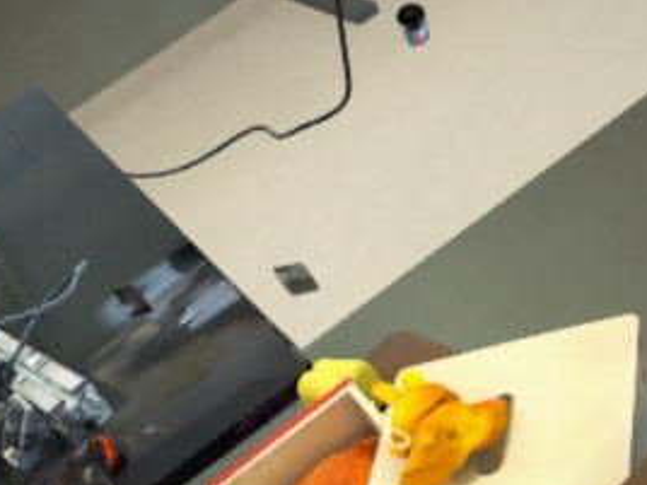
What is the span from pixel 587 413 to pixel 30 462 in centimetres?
53.6

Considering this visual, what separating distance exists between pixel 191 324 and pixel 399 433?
47.8 centimetres

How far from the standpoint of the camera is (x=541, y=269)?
7.465 ft

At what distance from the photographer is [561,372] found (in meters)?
0.705

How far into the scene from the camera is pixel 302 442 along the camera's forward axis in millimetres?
817

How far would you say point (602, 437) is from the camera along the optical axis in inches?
25.59

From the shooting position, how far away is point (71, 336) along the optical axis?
1.227 m

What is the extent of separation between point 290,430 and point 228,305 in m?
0.329

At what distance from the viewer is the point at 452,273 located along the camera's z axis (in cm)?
239.8

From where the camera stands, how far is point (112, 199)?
1439mm

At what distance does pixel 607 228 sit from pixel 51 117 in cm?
101.1

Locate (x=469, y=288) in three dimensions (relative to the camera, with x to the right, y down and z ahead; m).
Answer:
(0.260, 0.082, 2.335)

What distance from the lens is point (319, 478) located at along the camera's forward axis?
0.805 metres

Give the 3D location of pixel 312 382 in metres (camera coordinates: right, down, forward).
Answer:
(-0.008, 0.101, 0.944)
